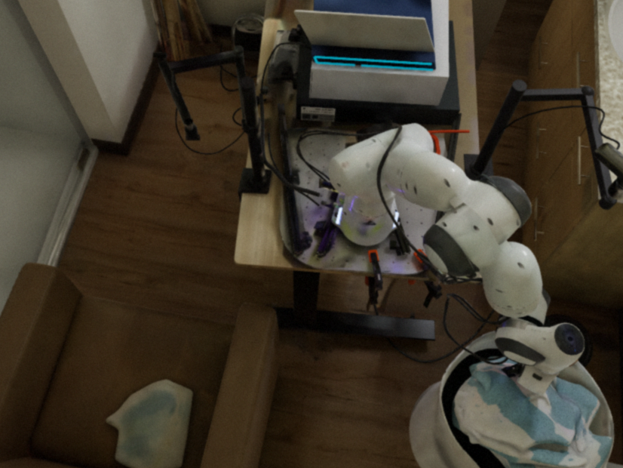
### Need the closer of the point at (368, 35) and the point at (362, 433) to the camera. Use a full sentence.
Comparing the point at (368, 35) with the point at (362, 433), the nearer to the camera is the point at (368, 35).

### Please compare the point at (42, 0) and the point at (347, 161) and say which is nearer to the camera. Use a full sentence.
Of the point at (42, 0) and the point at (347, 161), the lower depth value goes to the point at (347, 161).

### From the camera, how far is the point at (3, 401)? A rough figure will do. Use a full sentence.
The point at (3, 401) appears at a camera distance of 1.7 m.

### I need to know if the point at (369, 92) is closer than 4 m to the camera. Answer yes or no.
Yes

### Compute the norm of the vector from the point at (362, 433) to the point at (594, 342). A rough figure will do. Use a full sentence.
As the crow flies, the point at (362, 433) to the point at (594, 342) is 1.0 m.

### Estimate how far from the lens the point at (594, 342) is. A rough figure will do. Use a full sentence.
The range from the camera to the point at (594, 342) is 2.5 m.

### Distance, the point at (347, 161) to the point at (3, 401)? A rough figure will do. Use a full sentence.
In the real scene, the point at (347, 161) and the point at (3, 401) are separated by 1.1 m, point to point.

